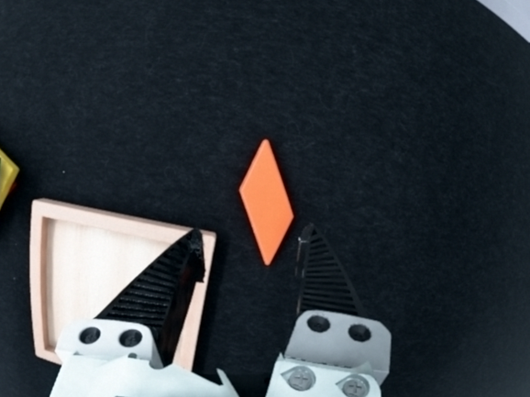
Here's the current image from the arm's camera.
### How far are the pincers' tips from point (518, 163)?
264 mm

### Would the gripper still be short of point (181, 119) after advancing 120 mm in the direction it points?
no

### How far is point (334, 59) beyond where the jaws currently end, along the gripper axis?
98 mm

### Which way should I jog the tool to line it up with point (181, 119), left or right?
left

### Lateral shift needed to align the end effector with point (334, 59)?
right: 58 mm

